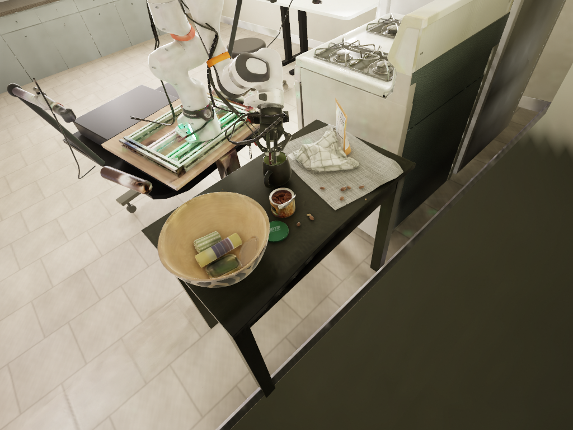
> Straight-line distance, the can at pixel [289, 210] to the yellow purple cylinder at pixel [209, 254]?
0.30 m
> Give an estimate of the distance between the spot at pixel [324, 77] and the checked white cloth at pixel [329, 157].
0.49 m
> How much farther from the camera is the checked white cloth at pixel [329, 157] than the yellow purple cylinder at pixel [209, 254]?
0.28 m
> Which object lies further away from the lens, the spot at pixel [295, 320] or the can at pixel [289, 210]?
the spot at pixel [295, 320]
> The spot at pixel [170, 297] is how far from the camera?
1.80 m
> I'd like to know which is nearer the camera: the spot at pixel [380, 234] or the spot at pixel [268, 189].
the spot at pixel [268, 189]
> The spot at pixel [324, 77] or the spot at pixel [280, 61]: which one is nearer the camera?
the spot at pixel [280, 61]
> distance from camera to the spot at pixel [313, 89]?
1.60 m
